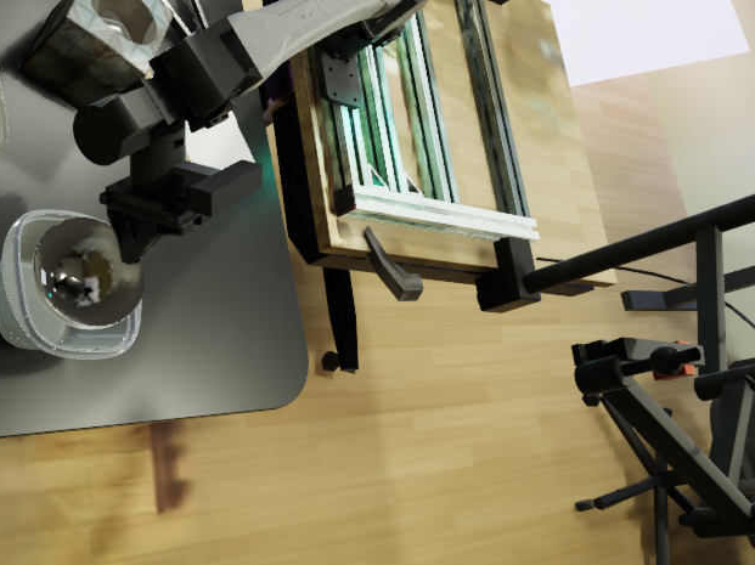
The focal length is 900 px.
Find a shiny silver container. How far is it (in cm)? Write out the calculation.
Position in the image: (80, 247)
Endpoints: (46, 233), (125, 318)
Span in pixels = sqrt((125 - 46)**2 + (318 - 233)**2) = 116 px
Actual span ~ 12.3 cm
Distance = focal length * actual span / span in pixels = 900 * 12.3 / 116 = 95.4 cm
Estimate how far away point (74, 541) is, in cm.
172.9
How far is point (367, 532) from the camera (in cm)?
219.2
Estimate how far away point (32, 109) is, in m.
1.086
